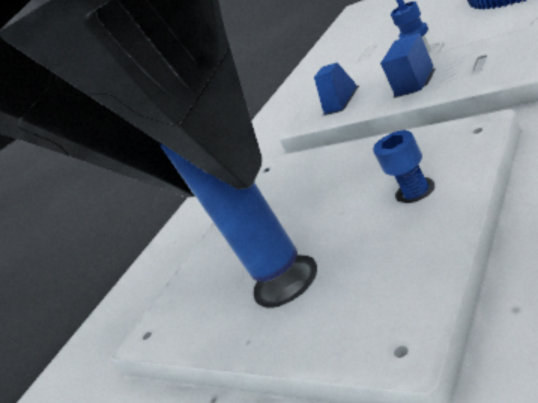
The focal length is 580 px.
the small blue cylinder at pixel <395, 151> major axis length: 2 cm
